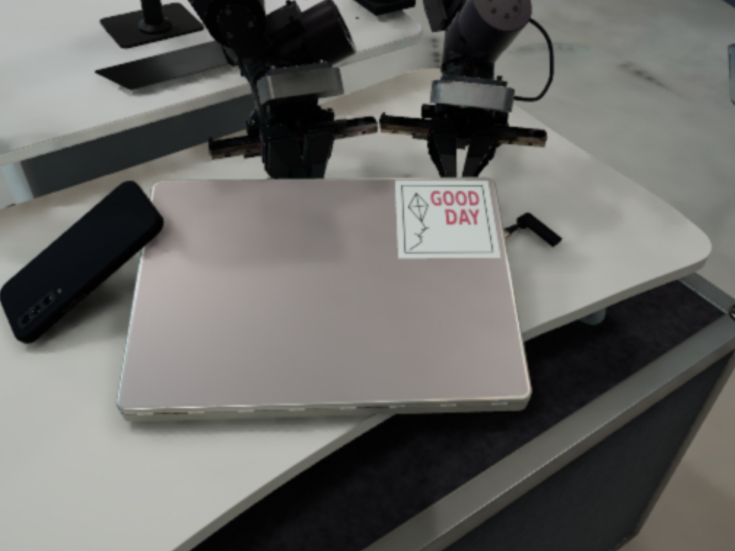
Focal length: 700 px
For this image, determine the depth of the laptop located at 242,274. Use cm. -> 60.4 cm.
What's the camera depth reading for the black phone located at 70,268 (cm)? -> 61.9 cm.
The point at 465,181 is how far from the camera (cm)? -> 66.6 cm.
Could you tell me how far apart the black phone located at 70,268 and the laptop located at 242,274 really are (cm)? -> 15.5 cm.
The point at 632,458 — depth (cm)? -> 87.7 cm.
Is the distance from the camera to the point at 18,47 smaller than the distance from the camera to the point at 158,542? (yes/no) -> No.
